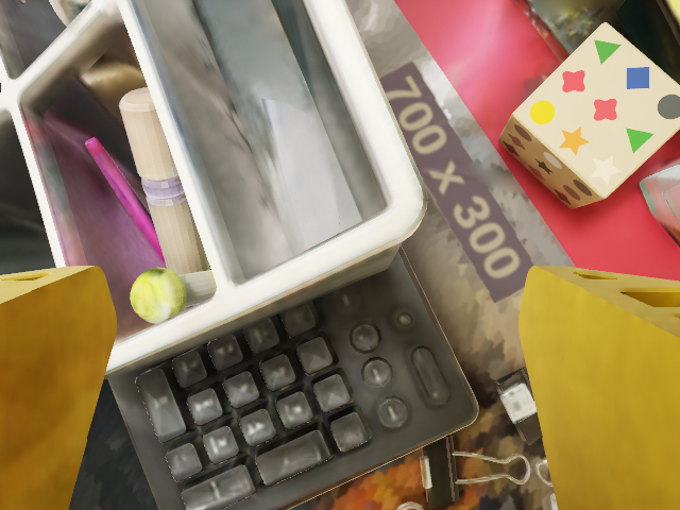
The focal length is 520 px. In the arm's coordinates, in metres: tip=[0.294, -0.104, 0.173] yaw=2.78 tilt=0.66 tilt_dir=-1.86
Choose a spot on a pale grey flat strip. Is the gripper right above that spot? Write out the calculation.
Pale grey flat strip: at (298, 138)
Where the gripper would land: (352, 304)
Gap right in the picture ≈ -0.025 m
Gap up in the picture ≈ 0.080 m
Picture right, in the arm's axes = (cos(yaw), sin(yaw)) = (cos(2.78), sin(2.78)) = (-0.935, 0.354)
Picture up, in the arm's axes = (-sin(yaw), cos(yaw)) = (-0.354, -0.935)
Move = gap right × picture right + gap up × picture up = -0.025 × (-0.935, 0.354) + 0.080 × (-0.354, -0.935) = (-0.005, -0.084) m
New position = tip + move = (0.294, -0.104) + (-0.005, -0.084) = (0.289, -0.188) m
Distance to move = √((-0.005)² + (-0.084)²) = 0.084 m
Lined up (within 0.02 m)? 0.084 ≥ 0.02, so no
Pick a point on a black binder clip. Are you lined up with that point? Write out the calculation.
Black binder clip: at (432, 466)
Where the gripper would land: (352, 304)
Gap right in the picture ≈ 0.039 m
Gap up in the picture ≈ -0.080 m
Picture right, in the arm's axes = (cos(yaw), sin(yaw)) = (cos(2.78), sin(2.78)) = (-0.935, 0.354)
Picture up, in the arm's axes = (-sin(yaw), cos(yaw)) = (-0.354, -0.935)
Move = gap right × picture right + gap up × picture up = 0.039 × (-0.935, 0.354) + (-0.080) × (-0.354, -0.935) = (-0.008, 0.089) m
New position = tip + move = (0.294, -0.104) + (-0.008, 0.089) = (0.286, -0.015) m
Distance to move = √((-0.008)² + 0.089²) = 0.089 m
Lined up (within 0.02 m)? 0.089 ≥ 0.02, so no
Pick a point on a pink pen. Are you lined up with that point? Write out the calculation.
Pink pen: at (123, 185)
Where the gripper would land: (352, 304)
Gap right in the picture ≈ -0.088 m
Gap up in the picture ≈ 0.046 m
Picture right, in the arm's axes = (cos(yaw), sin(yaw)) = (cos(2.78), sin(2.78)) = (-0.935, 0.354)
Picture up, in the arm's axes = (-sin(yaw), cos(yaw)) = (-0.354, -0.935)
Move = gap right × picture right + gap up × picture up = -0.088 × (-0.935, 0.354) + 0.046 × (-0.354, -0.935) = (0.066, -0.074) m
New position = tip + move = (0.294, -0.104) + (0.066, -0.074) = (0.360, -0.178) m
Distance to move = √(0.066² + (-0.074)²) = 0.099 m
Lined up (within 0.02 m)? 0.099 ≥ 0.02, so no
